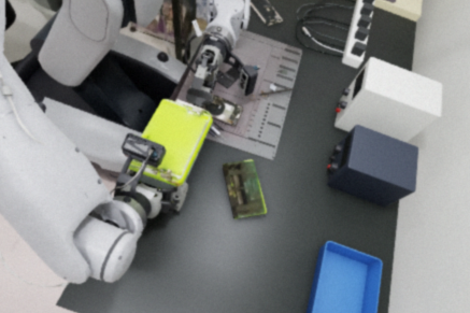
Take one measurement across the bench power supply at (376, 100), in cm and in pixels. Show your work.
Physical size ~ 22.7 cm
Edge pixels: (344, 88), (433, 121)
Apparent size = sqrt((433 - 344)**2 + (121 - 88)**2) = 95 px
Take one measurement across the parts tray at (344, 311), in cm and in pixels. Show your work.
Physical size ~ 13.6 cm
Edge pixels: (310, 289), (377, 303)
Apparent size = sqrt((377 - 310)**2 + (303 - 289)**2) = 68 px
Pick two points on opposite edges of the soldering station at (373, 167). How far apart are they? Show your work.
Physical size ~ 15.8 cm
Edge pixels: (363, 198), (386, 135)
Apparent size = sqrt((386 - 363)**2 + (198 - 135)**2) = 67 px
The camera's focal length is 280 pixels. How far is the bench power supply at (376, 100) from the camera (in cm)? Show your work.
Depth = focal length * physical size / apparent size = 280 * 22.7 / 95 = 66.9 cm
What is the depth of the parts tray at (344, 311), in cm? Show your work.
Depth = focal length * physical size / apparent size = 280 * 13.6 / 68 = 56.0 cm
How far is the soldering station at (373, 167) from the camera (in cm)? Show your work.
Depth = focal length * physical size / apparent size = 280 * 15.8 / 67 = 66.0 cm
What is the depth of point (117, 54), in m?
1.161
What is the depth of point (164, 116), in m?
0.589
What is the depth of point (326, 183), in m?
0.712
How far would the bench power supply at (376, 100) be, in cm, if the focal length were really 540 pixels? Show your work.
Depth = focal length * physical size / apparent size = 540 * 22.7 / 95 = 129.0 cm
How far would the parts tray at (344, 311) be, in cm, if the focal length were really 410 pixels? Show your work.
Depth = focal length * physical size / apparent size = 410 * 13.6 / 68 = 82.0 cm
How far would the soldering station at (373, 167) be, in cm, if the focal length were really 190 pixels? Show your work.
Depth = focal length * physical size / apparent size = 190 * 15.8 / 67 = 44.8 cm
